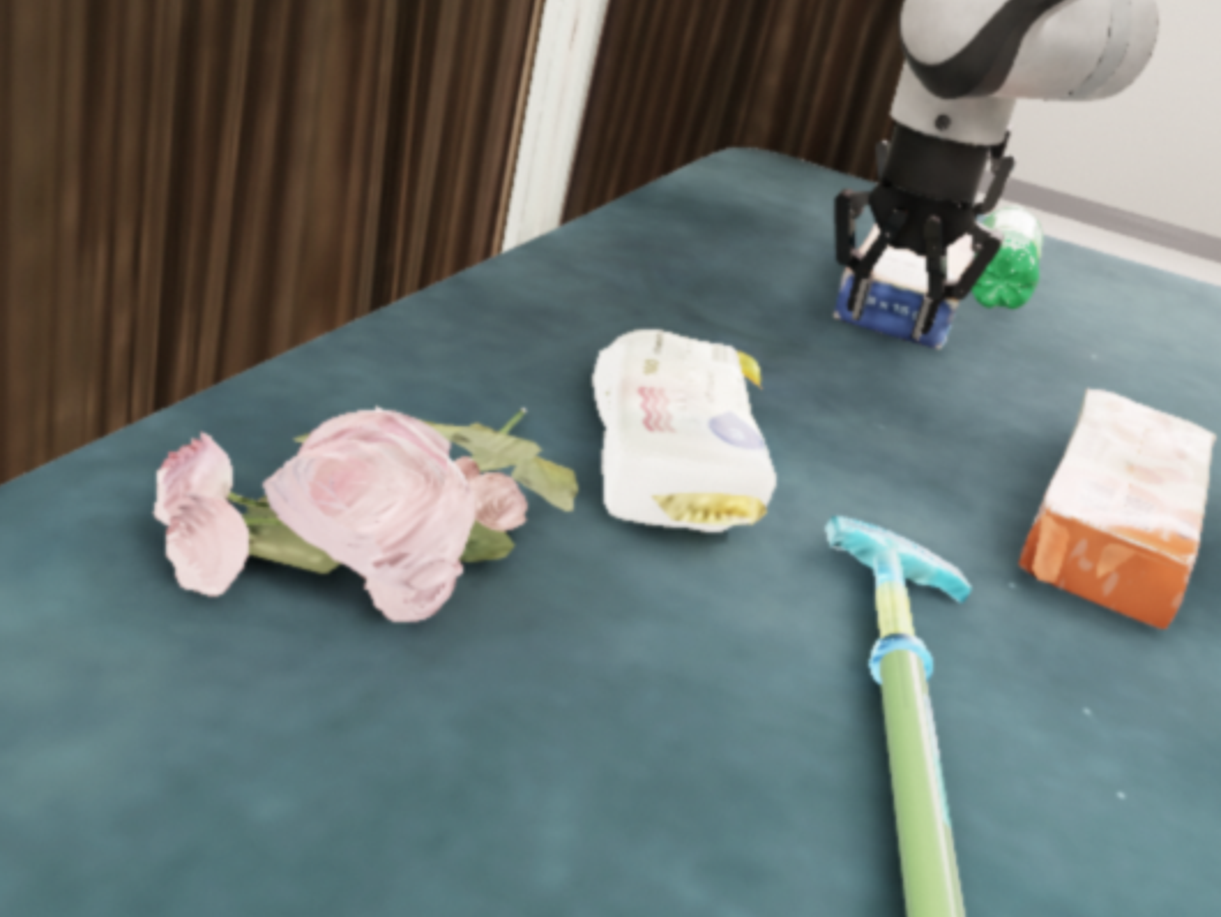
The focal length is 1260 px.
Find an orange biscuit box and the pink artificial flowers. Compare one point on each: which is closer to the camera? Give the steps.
Orange biscuit box: pixel (1090, 547), depth: about 73.8 cm
Pink artificial flowers: pixel (422, 526), depth: about 58.9 cm
Compare the depths: 58.9 < 73.8
Closer to the camera: pink artificial flowers
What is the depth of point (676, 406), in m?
0.773
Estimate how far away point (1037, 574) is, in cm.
74.8
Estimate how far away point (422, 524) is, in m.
0.588
